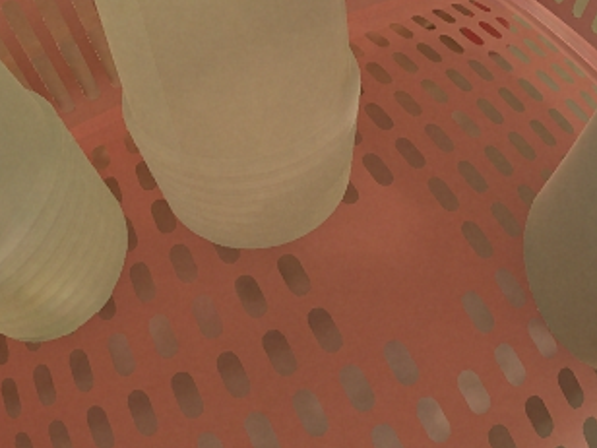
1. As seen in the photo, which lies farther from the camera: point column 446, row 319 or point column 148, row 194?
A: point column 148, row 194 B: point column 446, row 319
A
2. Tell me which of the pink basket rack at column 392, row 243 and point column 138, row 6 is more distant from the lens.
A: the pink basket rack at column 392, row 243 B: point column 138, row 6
A
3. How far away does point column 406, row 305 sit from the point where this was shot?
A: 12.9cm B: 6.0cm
A
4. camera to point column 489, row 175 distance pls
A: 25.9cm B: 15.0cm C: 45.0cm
B
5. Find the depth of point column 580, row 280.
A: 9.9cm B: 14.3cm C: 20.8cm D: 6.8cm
A
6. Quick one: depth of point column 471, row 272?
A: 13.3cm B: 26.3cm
A
